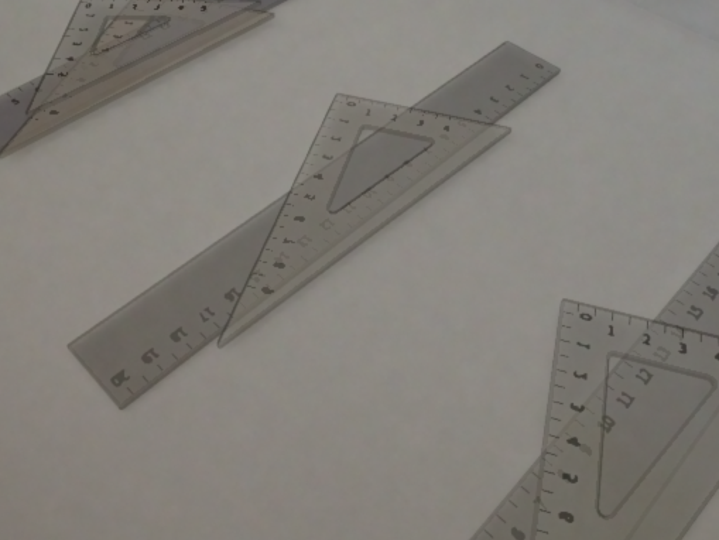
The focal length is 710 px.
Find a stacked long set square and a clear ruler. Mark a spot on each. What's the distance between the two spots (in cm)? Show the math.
Stacked long set square: pixel (48, 120), depth ≈ 26.1 cm
Clear ruler: pixel (120, 365), depth ≈ 19.9 cm
Offset in the image plane ≈ 9.1 cm
Depth offset = 26.1 − 19.9 = 6.2 cm
Distance = √(offset in the image plane² + depth offset²) = √(9.1² + 6.2²) = 11.0 cm
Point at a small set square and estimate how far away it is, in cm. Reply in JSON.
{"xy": [180, 14], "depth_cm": 30.1}
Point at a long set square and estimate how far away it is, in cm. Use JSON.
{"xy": [317, 245], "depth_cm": 22.4}
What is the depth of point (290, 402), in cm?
19.5
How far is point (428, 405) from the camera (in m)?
0.195
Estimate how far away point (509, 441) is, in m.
0.188
